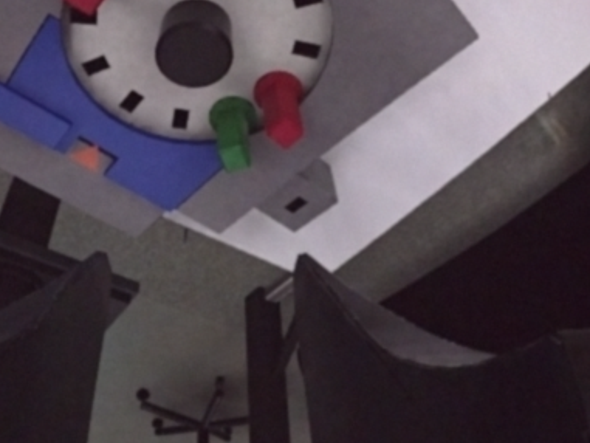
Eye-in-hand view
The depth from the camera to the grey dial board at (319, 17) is 23.2 centimeters.
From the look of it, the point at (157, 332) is 174.2 centimeters from the camera.
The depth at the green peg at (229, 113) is 25.7 centimeters.
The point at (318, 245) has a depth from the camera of 41.2 centimeters.
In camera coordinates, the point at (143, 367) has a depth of 193.8 centimeters.
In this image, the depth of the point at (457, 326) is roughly 123.9 centimeters.
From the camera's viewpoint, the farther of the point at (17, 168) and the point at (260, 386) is the point at (260, 386).
